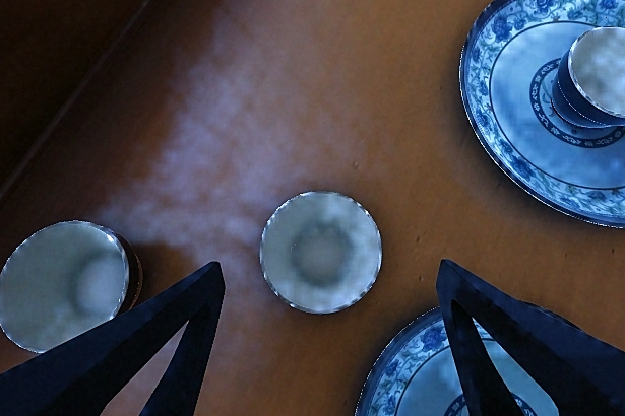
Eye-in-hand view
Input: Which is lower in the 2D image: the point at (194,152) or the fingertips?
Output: the fingertips
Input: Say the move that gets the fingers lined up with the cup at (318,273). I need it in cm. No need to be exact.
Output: 1 centimeter to the left, then 4 centimeters down
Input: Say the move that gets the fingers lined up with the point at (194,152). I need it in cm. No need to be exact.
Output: 9 centimeters to the left, then 1 centimeter up
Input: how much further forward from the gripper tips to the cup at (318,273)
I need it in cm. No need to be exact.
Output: 5 centimeters
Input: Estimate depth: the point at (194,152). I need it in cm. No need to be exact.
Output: 20 centimeters
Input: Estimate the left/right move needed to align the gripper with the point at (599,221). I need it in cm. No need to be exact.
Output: 15 centimeters to the right
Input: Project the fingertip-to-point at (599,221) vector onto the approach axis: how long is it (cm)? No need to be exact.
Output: 5 centimeters
